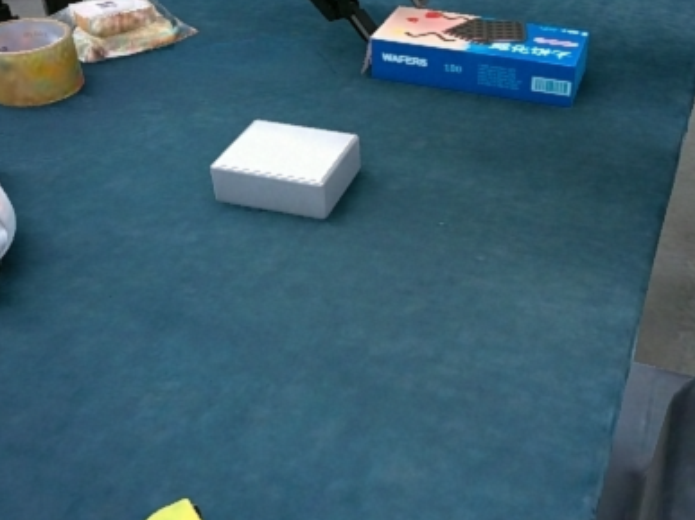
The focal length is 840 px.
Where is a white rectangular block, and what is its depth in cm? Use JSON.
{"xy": [307, 189], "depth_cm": 65.1}
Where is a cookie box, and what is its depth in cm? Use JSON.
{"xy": [498, 63], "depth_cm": 83.2}
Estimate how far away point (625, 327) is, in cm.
57.7
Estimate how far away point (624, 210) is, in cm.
69.4
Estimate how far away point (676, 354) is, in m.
1.678
